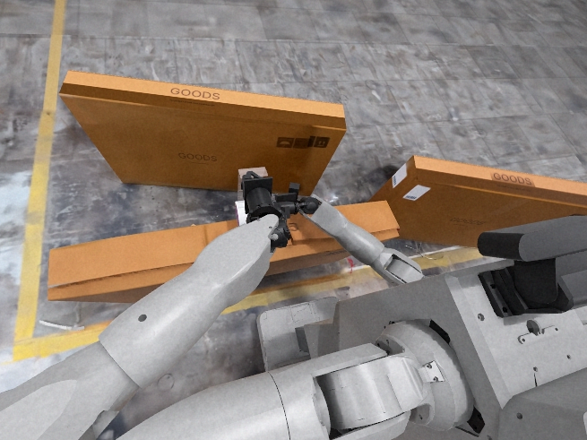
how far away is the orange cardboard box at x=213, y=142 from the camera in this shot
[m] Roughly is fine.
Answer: 1.4 m
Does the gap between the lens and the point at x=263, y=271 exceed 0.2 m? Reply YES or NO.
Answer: YES
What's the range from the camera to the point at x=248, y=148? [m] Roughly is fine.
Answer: 1.5 m
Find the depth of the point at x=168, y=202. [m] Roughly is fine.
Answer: 1.7 m
